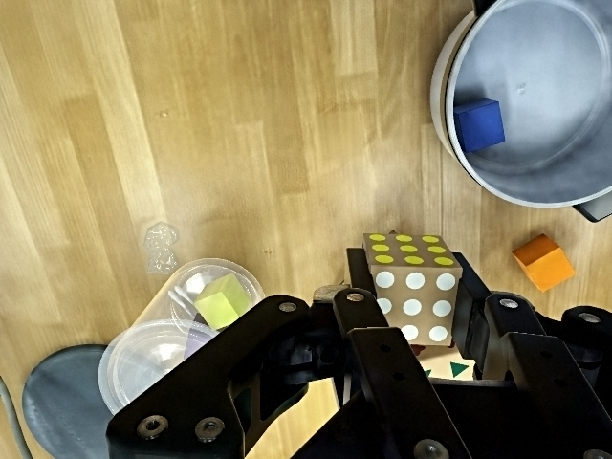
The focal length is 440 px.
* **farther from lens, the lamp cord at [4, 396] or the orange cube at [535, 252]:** lamp cord
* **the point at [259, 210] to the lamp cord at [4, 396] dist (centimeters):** 25.8
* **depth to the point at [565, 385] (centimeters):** 8.3
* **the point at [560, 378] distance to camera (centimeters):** 8.4
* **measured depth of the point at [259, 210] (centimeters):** 32.5
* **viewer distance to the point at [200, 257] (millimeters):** 340
